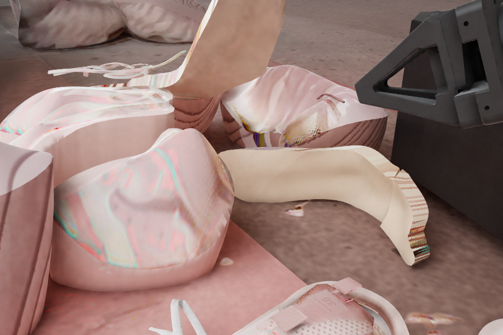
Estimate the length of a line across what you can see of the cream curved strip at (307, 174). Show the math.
Physical size ≈ 25.3 cm
Edge pixels: (241, 148), (426, 221)
Size in pixels = sqrt((426 - 241)^2 + (221 - 148)^2) = 199 px
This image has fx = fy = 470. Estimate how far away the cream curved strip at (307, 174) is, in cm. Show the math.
Distance from the camera = focal length * physical size / size in pixels = 470 * 25.3 / 199 = 59.8 cm
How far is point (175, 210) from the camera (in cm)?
46.3
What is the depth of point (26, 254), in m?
0.39
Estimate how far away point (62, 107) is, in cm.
53.9
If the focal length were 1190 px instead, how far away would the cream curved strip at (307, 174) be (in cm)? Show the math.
Distance from the camera = focal length * physical size / size in pixels = 1190 * 25.3 / 199 = 151.3 cm
